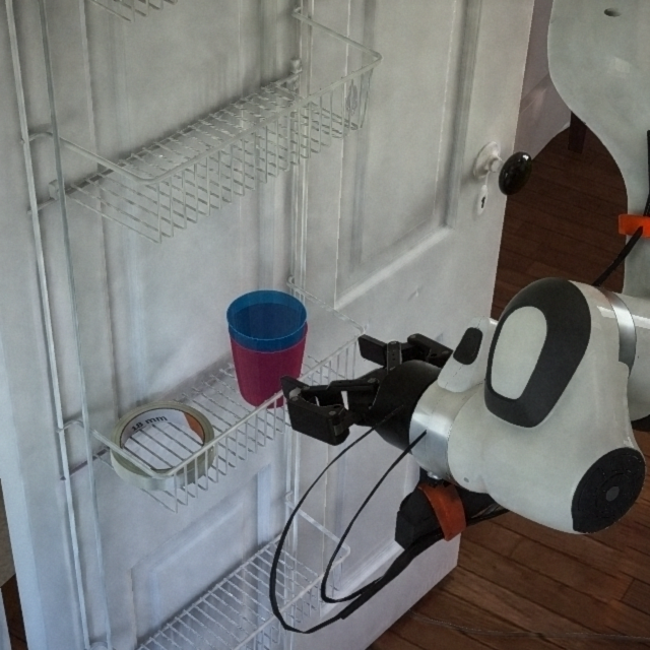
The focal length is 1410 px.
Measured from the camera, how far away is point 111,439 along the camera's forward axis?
133.1 cm

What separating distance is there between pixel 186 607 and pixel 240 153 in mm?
582

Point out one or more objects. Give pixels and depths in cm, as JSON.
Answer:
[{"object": "blue cup", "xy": [260, 320], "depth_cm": 139.5}, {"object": "tape roll", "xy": [126, 431], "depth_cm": 134.7}]

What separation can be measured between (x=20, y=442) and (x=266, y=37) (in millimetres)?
425

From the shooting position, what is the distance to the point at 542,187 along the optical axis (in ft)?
10.23

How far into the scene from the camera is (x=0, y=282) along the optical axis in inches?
45.10

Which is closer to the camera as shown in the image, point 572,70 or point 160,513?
point 572,70

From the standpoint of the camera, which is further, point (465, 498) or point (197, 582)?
point (197, 582)

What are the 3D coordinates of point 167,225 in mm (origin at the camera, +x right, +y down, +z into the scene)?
(-144, -90, 1283)

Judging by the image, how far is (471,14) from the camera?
59.93 inches

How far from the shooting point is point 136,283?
1290 mm

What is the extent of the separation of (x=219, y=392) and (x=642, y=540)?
1128 mm

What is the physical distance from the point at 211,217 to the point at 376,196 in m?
0.27

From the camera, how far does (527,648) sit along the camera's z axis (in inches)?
83.92

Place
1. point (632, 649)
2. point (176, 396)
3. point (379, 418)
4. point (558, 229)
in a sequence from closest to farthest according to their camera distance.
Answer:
point (379, 418)
point (176, 396)
point (632, 649)
point (558, 229)

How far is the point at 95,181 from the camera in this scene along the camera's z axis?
118.3 cm

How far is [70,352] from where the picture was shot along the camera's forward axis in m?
1.25

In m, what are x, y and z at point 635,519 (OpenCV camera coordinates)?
(0.516, 0.323, 2.343)
